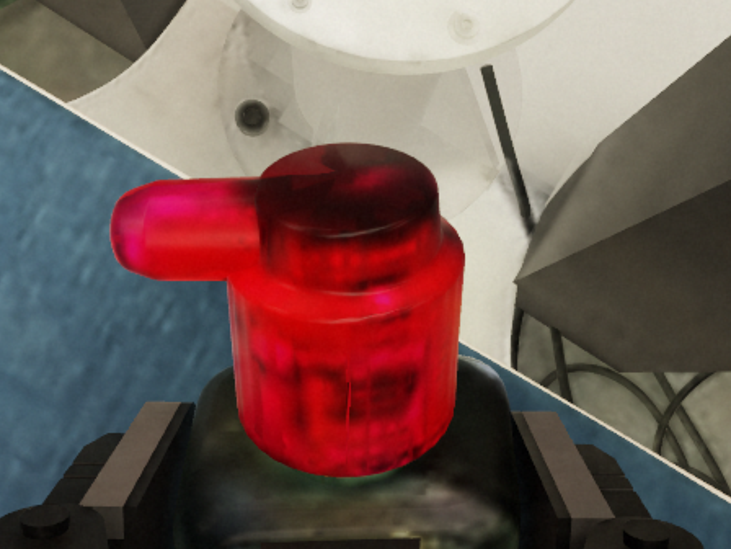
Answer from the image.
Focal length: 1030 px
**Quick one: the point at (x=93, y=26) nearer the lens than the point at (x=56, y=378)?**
no

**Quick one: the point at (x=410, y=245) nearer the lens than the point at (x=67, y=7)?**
yes

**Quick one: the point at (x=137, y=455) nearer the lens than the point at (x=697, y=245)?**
yes

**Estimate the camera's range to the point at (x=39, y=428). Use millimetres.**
219 mm

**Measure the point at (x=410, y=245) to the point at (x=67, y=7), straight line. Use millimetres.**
854 mm

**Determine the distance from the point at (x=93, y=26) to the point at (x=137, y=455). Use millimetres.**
841 mm

